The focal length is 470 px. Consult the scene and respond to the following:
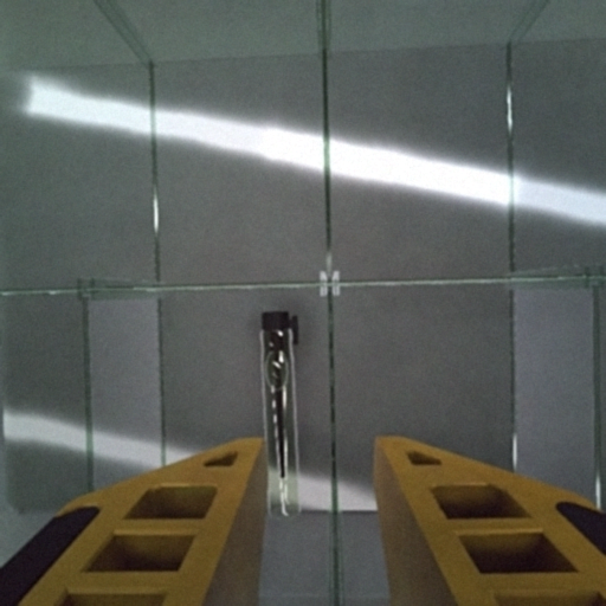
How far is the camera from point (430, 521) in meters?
0.062

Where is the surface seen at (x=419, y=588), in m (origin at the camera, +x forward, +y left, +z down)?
(0.063, -0.016, 0.038)

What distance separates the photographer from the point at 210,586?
51 mm

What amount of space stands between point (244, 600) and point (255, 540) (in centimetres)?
1.2

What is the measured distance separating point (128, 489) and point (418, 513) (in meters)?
0.043

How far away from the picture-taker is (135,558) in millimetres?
64

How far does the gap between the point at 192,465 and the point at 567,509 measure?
0.188ft

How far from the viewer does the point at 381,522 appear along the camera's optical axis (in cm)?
9.1

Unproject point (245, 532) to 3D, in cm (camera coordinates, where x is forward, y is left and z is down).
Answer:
(7.3, 0.9, 3.5)

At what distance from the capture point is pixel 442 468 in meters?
0.077

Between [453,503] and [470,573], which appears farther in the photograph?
[453,503]

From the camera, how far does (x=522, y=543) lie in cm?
6.1

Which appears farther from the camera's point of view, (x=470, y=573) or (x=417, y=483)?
(x=417, y=483)

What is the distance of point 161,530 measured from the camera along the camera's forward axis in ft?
0.202

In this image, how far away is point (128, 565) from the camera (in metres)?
0.064
